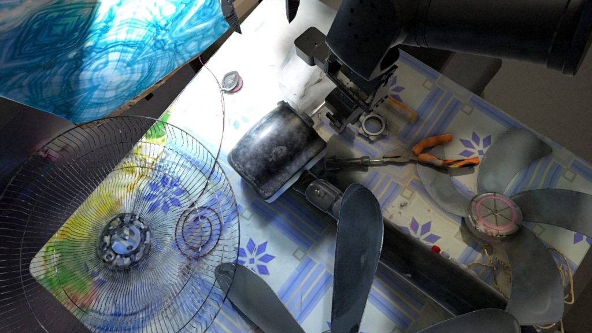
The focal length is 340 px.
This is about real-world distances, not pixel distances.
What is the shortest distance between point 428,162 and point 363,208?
0.204m

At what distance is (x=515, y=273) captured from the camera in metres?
0.590

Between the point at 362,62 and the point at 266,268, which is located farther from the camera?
the point at 266,268

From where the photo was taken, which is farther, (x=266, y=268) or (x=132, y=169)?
(x=132, y=169)

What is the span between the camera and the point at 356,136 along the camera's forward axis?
742 mm

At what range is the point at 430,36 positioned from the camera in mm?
369

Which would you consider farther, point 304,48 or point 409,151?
point 409,151

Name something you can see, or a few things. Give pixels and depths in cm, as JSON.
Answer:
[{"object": "black fan motor", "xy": [276, 169], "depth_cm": 62.1}, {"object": "dark fan blades", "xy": [360, 273], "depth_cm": 56.6}, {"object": "orange handled knife", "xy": [409, 113], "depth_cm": 72.8}, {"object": "dark grey screwdriver", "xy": [338, 162], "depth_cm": 70.5}, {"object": "grey fan blade", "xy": [528, 275], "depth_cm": 58.2}, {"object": "orange handled pliers", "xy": [425, 158], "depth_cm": 69.4}]

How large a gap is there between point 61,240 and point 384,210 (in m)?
0.685

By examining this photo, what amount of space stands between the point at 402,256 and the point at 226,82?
1.730ft

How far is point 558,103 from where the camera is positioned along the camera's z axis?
1.466 m

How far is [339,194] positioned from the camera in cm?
64.2

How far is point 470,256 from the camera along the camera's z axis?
66.7cm

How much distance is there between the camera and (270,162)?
61.4cm

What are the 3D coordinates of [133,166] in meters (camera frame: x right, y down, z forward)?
(-0.362, -0.001, 0.751)

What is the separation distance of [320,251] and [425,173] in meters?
0.271

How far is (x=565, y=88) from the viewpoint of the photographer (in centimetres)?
147.9

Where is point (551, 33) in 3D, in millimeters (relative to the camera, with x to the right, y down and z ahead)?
(224, -116, 296)
